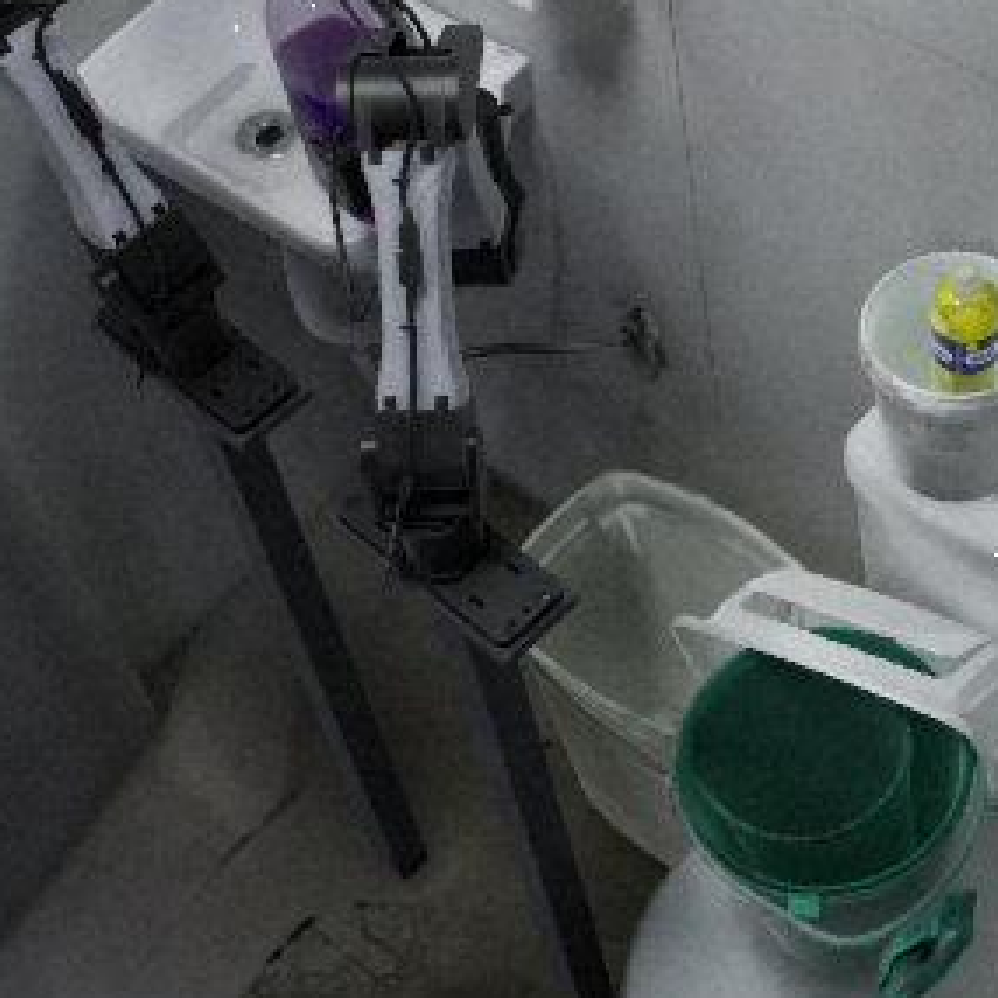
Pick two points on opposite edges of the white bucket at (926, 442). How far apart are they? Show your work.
True size ≈ 22.4 cm
Edges: (955, 253), (955, 504)
Size in pixels = 504 - 253 = 251 px
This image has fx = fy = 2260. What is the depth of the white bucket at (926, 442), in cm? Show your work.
Distance from the camera = focal length × true size / size in pixels = 2260 × 22.4 / 251 = 201.7 cm
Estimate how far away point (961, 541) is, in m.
2.000
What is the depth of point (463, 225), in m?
1.836
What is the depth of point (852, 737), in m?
2.123
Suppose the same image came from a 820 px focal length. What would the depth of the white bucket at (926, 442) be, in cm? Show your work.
Distance from the camera = focal length × true size / size in pixels = 820 × 22.4 / 251 = 73.2 cm
